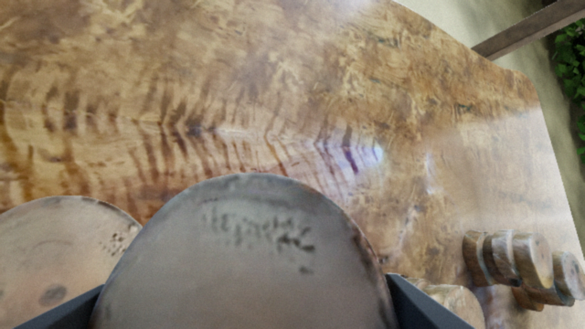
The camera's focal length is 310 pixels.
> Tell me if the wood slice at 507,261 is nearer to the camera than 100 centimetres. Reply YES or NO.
YES
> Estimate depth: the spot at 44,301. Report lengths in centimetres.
11.9 centimetres
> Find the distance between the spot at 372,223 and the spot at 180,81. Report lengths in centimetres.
26.7 centimetres
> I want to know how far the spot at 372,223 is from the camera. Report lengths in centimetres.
38.0 centimetres
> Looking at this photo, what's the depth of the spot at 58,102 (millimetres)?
233 millimetres
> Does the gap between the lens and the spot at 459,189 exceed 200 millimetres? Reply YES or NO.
YES
